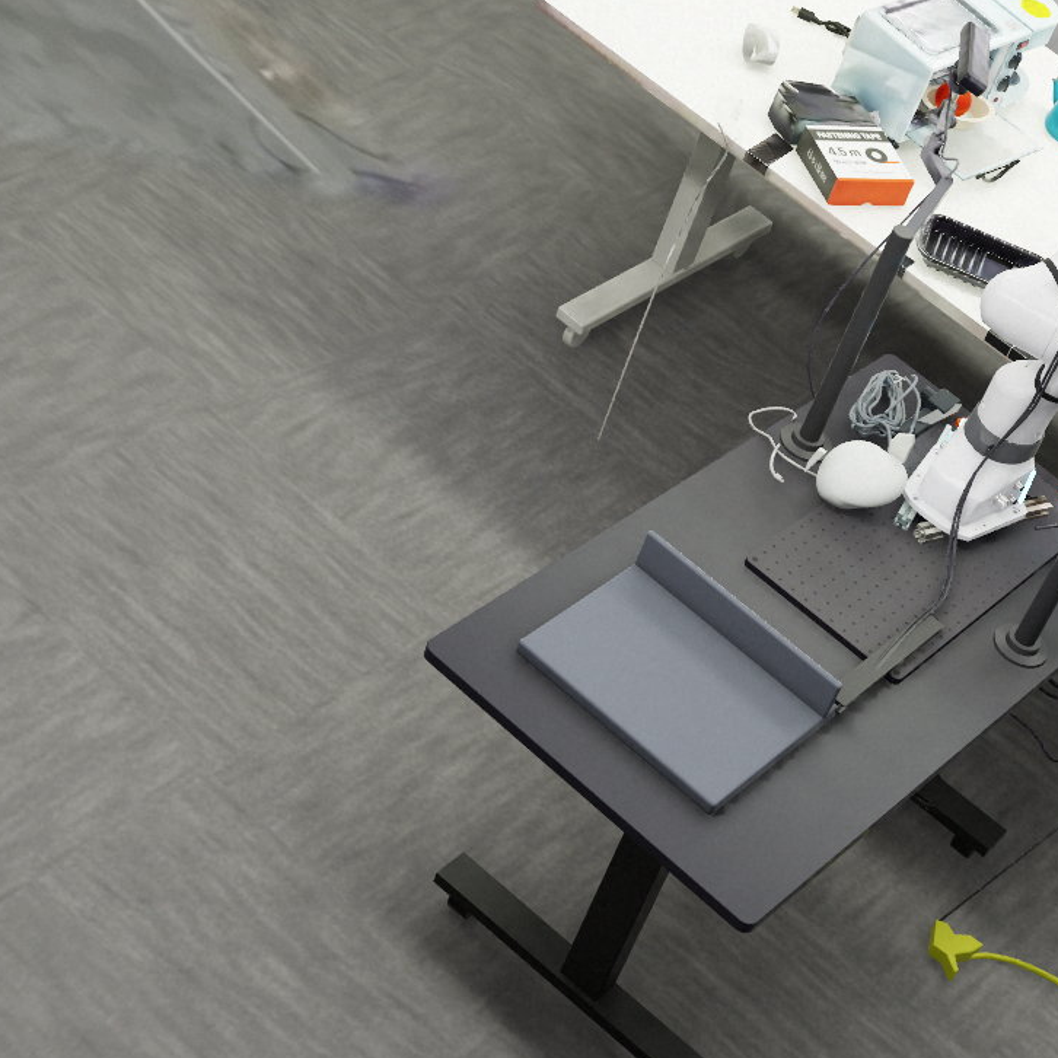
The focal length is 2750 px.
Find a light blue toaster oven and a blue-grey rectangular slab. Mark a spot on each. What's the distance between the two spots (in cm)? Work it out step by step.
Light blue toaster oven: at (1038, 16), depth ≈ 520.8 cm
Blue-grey rectangular slab: at (681, 640), depth ≈ 397.9 cm
Offset across the image ≈ 127.0 cm
Depth offset = 520.8 - 397.9 = 122.9 cm
Distance = √(offset across the image² + depth offset²) = √(127.0² + 122.9²) = 176.7 cm
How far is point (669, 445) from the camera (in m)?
5.49
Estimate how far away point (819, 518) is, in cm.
430.1
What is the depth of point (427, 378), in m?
5.41
